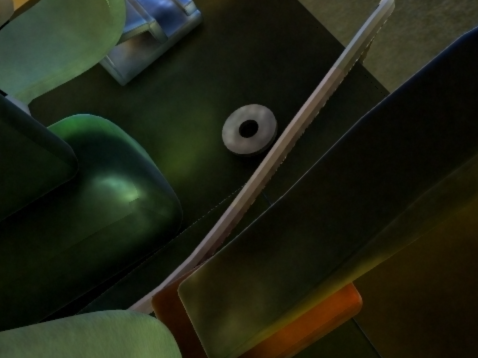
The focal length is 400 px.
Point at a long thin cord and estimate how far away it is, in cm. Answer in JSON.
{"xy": [337, 74], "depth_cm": 10.7}
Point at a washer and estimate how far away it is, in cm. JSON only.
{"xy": [244, 117], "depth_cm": 13.6}
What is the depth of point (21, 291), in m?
0.108
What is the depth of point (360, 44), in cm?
10.9
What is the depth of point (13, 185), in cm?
10.1
